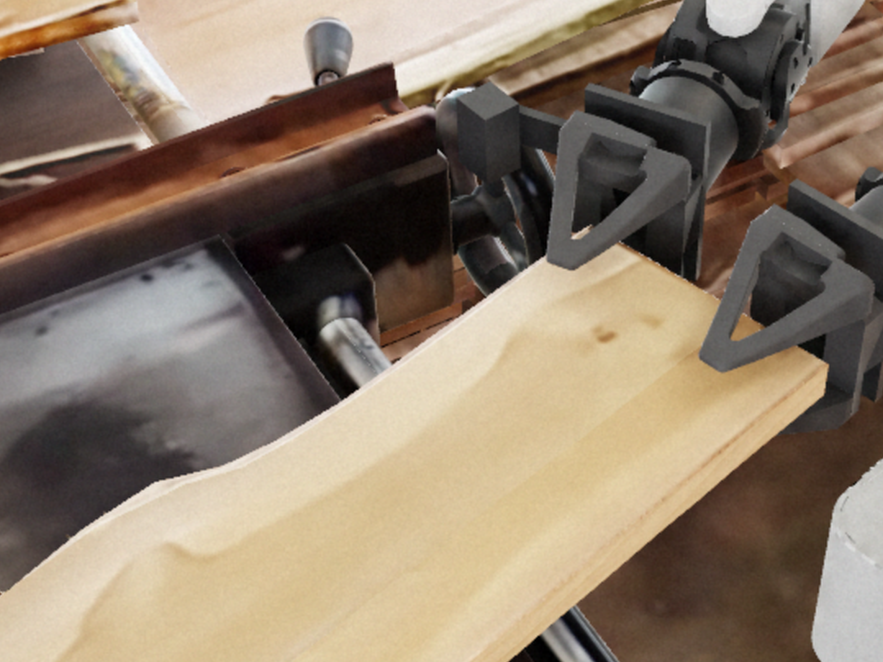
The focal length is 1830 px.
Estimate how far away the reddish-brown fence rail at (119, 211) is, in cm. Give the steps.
Real size ~ 5.5 cm
Edge pixels: (102, 164), (139, 263)
Size in pixels = sqrt((139 - 102)**2 + (263 - 164)**2) = 106 px
Depth = focal length * real size / size in pixels = 1830 * 5.5 / 106 = 95.0 cm
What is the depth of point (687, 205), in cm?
89.6
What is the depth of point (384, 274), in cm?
101.5
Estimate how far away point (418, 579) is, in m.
0.737
